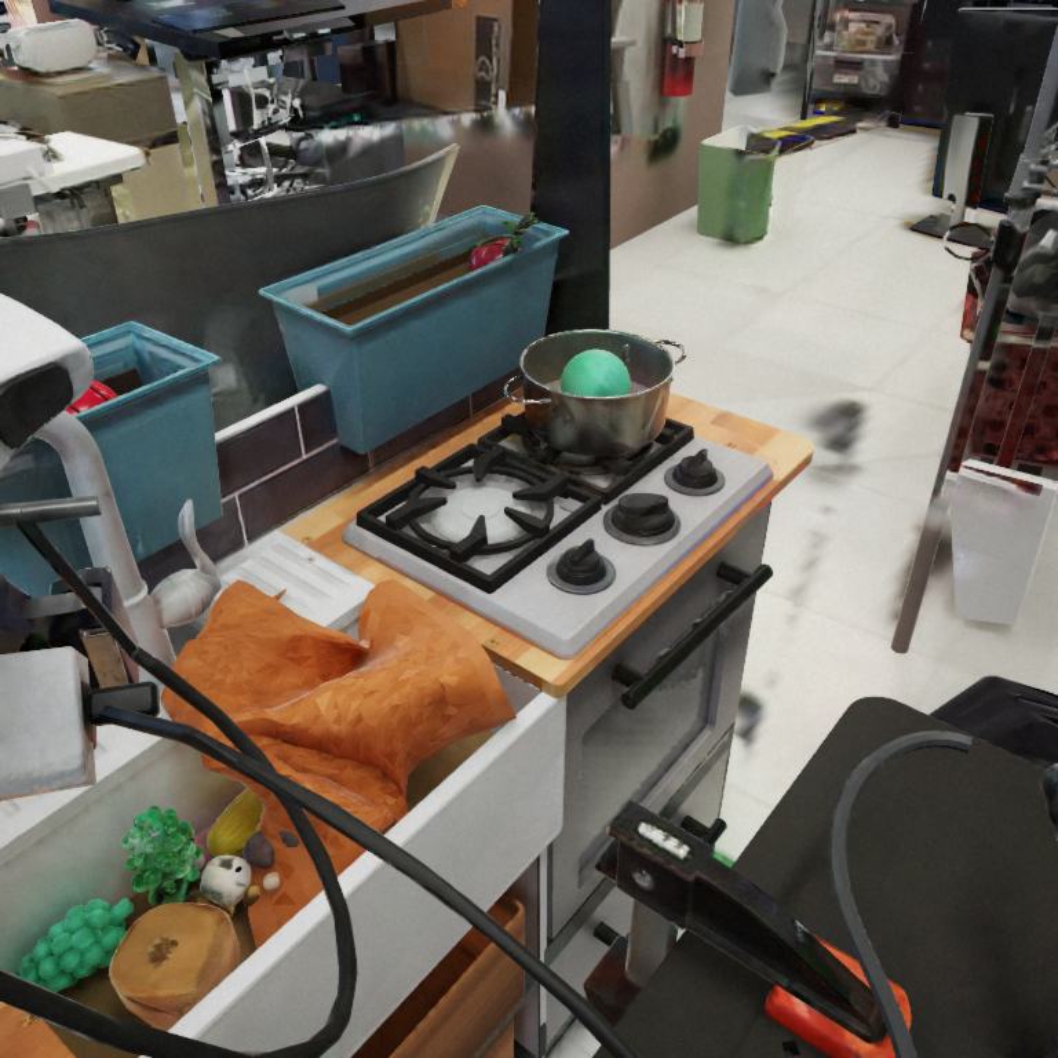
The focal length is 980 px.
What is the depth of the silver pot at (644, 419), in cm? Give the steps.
Actual span ≈ 12.7 cm
Edge pixels: (515, 376), (667, 406)
Span in the image = √((667 − 515)² + (406 − 376)²) = 155 px
Distance from the camera = focal length × actual span ÷ span in the image = 980 × 12.7 ÷ 155 = 80.3 cm
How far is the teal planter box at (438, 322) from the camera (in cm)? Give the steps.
Actual span ≈ 14.6 cm
Edge pixels: (403, 235), (467, 395)
Span in the image = √((467 − 403)² + (395 − 235)²) = 172 px
Distance from the camera = focal length × actual span ÷ span in the image = 980 × 14.6 ÷ 172 = 83.2 cm
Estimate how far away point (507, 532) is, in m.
0.741
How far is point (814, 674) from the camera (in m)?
1.455
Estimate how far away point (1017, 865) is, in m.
0.369
